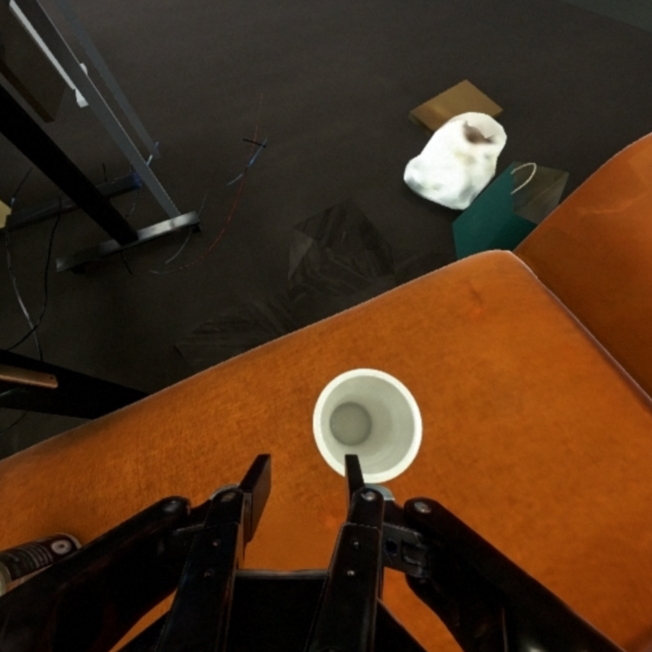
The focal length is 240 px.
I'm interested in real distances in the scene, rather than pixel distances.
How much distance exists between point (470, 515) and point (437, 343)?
0.766 feet

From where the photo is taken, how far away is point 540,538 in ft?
0.90

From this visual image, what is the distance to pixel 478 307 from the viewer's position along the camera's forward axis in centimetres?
41.1

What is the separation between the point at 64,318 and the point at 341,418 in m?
1.28

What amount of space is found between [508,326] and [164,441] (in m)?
0.56

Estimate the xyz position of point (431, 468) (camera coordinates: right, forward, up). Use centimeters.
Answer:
(14.2, 31.0, -19.3)

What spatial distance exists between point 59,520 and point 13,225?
5.614 feet

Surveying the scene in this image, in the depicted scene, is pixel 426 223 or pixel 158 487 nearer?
pixel 158 487

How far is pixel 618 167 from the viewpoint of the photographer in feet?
1.19

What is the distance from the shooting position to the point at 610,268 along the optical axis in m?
0.38

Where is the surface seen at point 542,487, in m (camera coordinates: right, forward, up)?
(0.281, 0.296, -0.211)

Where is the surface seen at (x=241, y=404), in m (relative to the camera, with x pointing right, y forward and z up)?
(-0.129, 0.363, -0.123)

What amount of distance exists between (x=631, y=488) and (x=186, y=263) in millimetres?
1376

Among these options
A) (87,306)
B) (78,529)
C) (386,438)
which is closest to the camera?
(386,438)

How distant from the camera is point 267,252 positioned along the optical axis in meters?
1.11

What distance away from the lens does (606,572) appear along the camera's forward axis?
0.851 ft

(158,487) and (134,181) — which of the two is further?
(134,181)

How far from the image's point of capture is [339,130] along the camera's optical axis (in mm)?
1528

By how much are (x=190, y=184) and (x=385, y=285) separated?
118.1cm

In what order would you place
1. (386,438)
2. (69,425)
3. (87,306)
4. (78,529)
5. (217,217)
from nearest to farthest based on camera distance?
1. (386,438)
2. (78,529)
3. (69,425)
4. (87,306)
5. (217,217)

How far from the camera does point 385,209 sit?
3.922 ft

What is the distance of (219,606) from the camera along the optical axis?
1.77 inches

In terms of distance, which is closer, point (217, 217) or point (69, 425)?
point (69, 425)
